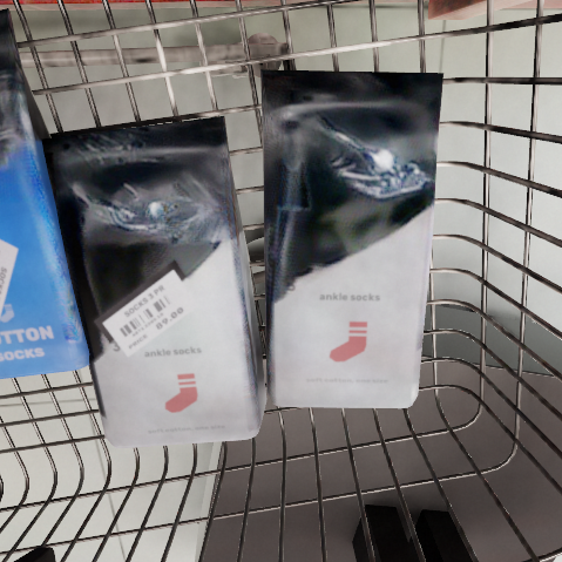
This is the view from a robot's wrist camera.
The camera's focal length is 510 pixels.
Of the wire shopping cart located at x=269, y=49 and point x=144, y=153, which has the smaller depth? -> point x=144, y=153
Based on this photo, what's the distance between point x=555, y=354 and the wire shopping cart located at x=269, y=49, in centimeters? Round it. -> 60 centimeters
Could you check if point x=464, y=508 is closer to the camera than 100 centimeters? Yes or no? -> yes
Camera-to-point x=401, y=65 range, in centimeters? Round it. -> 76 centimeters
